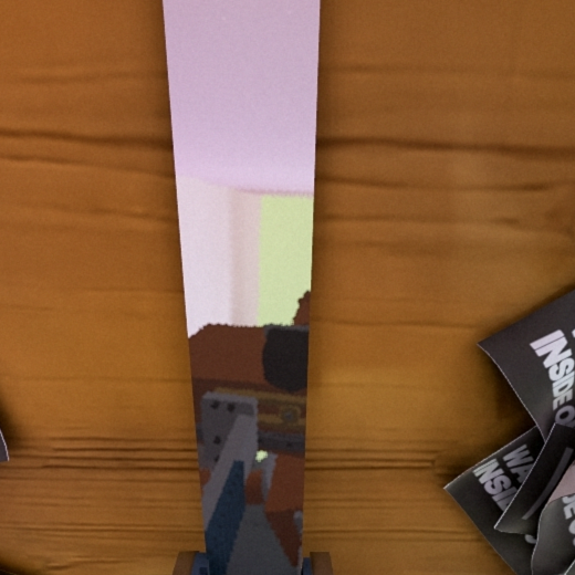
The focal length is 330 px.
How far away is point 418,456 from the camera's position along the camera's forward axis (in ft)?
0.38

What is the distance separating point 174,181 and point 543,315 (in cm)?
11.0

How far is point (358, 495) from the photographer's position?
11.8cm

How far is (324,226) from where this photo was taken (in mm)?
93

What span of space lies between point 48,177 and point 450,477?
6.21 inches

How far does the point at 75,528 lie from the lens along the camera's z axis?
120 millimetres

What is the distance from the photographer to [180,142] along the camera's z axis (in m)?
0.06

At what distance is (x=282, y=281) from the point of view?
0.224ft

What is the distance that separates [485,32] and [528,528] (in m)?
0.15

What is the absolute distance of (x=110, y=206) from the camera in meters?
0.09

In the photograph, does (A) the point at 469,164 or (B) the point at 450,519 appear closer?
(A) the point at 469,164

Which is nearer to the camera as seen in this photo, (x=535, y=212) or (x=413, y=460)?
(x=535, y=212)

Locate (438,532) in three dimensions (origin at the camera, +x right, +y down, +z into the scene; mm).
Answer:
(57, 93, 124)

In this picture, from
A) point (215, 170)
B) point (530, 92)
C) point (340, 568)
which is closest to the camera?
point (215, 170)

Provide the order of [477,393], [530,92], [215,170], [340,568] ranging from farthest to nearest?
[340,568]
[477,393]
[530,92]
[215,170]

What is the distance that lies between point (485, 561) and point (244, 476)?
11.7 centimetres

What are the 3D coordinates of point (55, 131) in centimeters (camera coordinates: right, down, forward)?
(-5.9, -4.0, 8.5)

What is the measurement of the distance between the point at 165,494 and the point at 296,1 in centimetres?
14.4

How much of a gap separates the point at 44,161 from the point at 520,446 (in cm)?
16.7

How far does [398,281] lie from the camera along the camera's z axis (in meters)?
0.10

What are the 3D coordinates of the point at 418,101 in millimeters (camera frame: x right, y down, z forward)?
(32, -46, 85)

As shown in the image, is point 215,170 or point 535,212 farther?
point 535,212

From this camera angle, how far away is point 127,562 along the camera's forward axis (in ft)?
0.41
